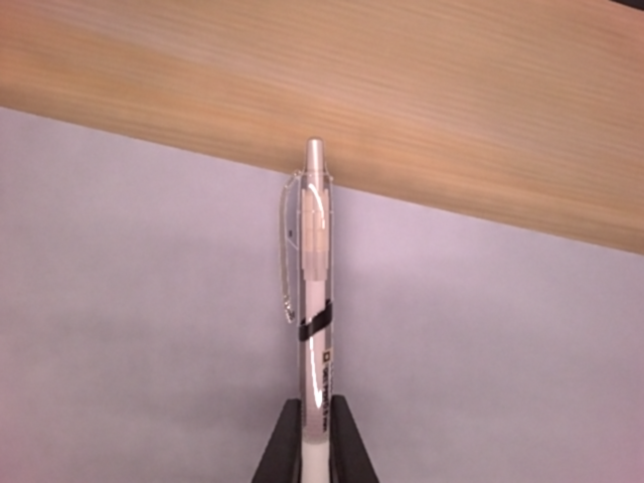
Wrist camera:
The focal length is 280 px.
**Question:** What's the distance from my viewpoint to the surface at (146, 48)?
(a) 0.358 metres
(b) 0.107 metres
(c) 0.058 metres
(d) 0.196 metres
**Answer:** b

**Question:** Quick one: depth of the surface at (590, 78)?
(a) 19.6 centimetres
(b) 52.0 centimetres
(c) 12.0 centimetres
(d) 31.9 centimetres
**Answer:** c

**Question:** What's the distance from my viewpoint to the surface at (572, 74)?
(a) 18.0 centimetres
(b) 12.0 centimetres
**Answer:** b

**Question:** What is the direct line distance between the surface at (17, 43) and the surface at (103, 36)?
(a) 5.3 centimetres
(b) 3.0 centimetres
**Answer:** b

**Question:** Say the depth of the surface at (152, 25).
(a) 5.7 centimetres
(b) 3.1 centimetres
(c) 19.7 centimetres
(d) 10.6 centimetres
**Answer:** d

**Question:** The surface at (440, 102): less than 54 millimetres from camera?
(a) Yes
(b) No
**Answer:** b

